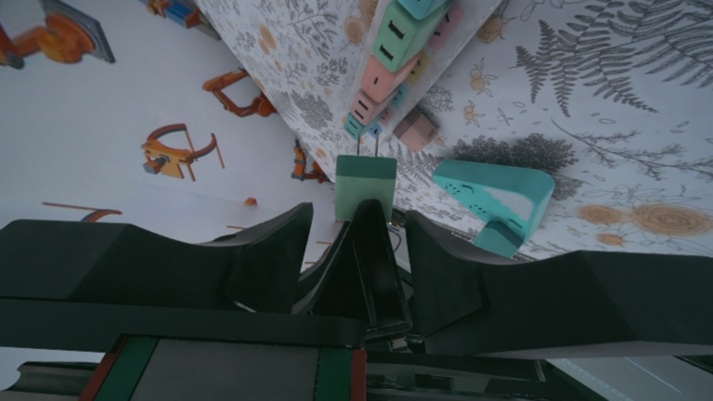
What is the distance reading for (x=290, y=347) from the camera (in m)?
0.03

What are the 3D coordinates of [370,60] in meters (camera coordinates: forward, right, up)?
(0.181, 0.012, 0.115)

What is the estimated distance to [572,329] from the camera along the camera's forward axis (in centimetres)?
3.4

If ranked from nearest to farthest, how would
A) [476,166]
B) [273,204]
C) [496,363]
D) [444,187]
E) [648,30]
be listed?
[496,363], [648,30], [476,166], [444,187], [273,204]

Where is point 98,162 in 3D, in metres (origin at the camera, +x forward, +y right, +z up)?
(0.515, -0.604, 0.088)

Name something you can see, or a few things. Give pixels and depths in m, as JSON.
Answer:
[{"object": "pink plug", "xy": [416, 125], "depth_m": 0.271}, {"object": "teal triangular power strip", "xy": [503, 189], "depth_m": 0.221}, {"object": "green plug", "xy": [351, 176], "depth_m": 0.146}]

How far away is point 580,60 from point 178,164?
78.6cm

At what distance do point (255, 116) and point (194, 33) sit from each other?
227 millimetres

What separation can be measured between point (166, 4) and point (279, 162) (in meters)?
0.45

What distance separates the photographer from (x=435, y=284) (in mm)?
88

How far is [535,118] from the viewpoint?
198mm

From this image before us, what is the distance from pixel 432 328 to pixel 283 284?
6.9 cm

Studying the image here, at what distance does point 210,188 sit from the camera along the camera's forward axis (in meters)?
0.66

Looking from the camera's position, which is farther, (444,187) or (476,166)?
(444,187)

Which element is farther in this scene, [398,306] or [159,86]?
[159,86]

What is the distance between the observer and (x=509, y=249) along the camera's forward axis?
0.884 feet

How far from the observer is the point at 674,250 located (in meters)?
0.20

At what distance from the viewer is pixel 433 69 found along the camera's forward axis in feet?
0.64
